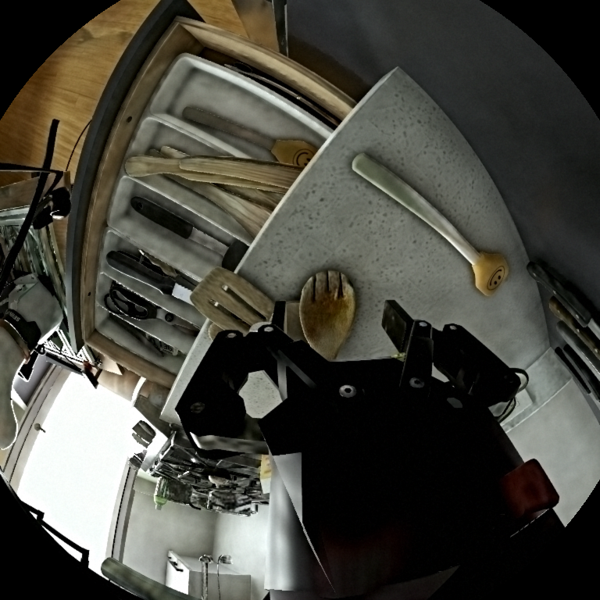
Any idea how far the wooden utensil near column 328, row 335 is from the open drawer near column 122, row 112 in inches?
14.5

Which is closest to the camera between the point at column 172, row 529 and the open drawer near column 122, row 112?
open drawer near column 122, row 112

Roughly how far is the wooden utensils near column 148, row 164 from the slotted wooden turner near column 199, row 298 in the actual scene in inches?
8.4

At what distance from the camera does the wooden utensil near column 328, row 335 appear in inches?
10.1

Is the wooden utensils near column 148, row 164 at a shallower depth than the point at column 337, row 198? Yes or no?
no

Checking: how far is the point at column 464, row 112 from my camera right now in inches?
4.5

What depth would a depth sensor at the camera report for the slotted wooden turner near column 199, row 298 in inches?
8.5

